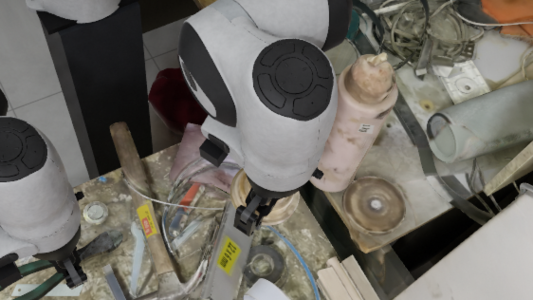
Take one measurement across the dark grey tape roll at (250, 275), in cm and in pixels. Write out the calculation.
Actual size ≈ 5.9 cm
Opposite edges: (246, 262), (283, 272)
Size in the image = √((283 - 246)² + (272 - 262)²) = 38 px
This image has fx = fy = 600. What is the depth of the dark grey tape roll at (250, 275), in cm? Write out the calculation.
Distance from the camera = focal length · actual size / size in the image = 600 · 5.9 / 38 = 93.2 cm
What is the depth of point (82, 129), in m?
1.27
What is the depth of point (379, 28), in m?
1.04
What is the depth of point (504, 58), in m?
1.07
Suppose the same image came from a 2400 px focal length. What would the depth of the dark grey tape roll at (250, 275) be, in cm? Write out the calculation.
Distance from the camera = focal length · actual size / size in the image = 2400 · 5.9 / 38 = 372.6 cm
